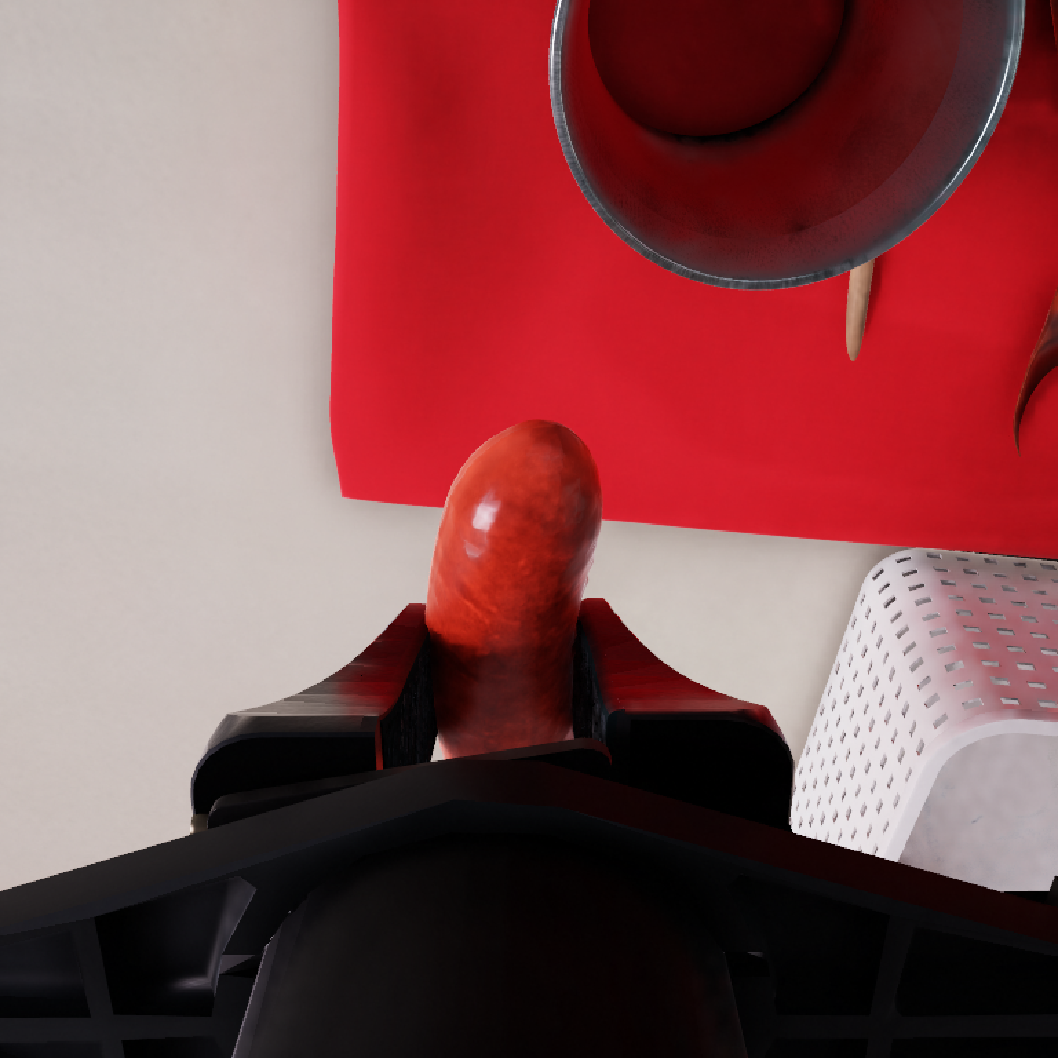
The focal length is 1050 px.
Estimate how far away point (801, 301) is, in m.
0.274
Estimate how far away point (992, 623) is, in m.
0.287
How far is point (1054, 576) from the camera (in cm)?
31.5
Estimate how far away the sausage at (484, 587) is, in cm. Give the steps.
Real size ≈ 2.7 cm
Edges: (428, 580), (581, 600)
Size in the image = √((581 - 428)² + (600 - 580)²) = 154 px
Distance from the camera = focal length × real size / size in the image = 1050 × 2.7 / 154 = 18.4 cm
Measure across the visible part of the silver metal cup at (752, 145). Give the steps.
Real size ≈ 7.3 cm
Edges: (561, 145), (986, 145)
Size in the image = 986 - 561 = 425 px
